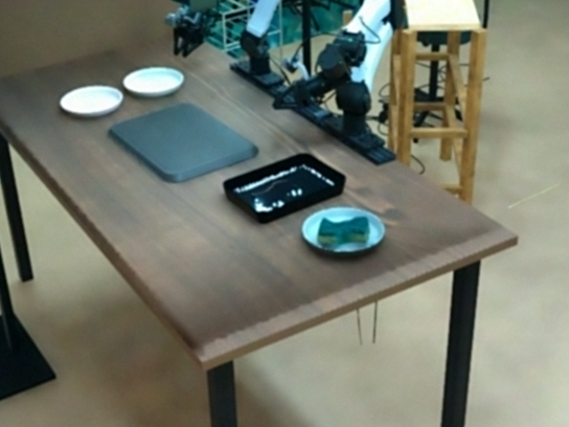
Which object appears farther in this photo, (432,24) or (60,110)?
(432,24)

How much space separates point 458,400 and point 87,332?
1310 mm

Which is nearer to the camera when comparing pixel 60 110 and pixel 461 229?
pixel 461 229

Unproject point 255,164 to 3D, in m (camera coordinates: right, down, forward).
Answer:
(-0.077, -0.129, 2.586)

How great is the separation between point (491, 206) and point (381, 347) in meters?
0.983

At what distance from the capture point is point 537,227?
371.5cm

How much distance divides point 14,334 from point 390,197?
1.363 meters

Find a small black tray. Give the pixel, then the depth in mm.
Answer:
(301, 175), 2509 mm

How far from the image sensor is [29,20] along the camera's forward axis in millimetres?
3119

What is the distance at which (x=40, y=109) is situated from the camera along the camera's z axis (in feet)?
9.588

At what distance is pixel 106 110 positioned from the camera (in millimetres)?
2854

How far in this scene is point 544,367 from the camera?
303.9 cm

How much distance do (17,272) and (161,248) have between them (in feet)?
4.785

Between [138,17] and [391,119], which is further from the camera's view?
[391,119]

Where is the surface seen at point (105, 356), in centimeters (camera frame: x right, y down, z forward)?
(-57.8, 46.1, 310.9)

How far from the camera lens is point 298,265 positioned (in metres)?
2.181

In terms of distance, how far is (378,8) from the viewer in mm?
2558

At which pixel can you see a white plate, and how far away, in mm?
(138, 82), 3059 mm

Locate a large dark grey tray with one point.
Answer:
[183,139]

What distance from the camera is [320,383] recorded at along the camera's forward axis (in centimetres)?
298.8
